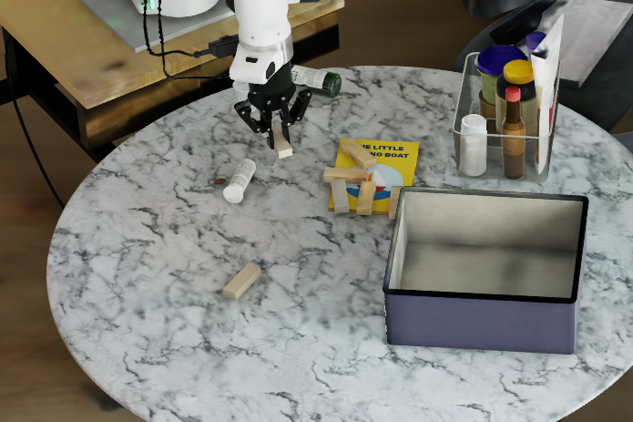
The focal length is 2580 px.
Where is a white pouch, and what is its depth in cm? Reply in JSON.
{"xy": [546, 58], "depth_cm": 432.1}
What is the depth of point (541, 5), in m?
5.347
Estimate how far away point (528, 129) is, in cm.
445.7
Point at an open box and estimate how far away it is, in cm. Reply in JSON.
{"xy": [513, 270], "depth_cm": 423.5}
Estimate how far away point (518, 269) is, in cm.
423.6
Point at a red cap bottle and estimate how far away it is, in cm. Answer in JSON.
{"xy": [512, 111], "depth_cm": 435.5}
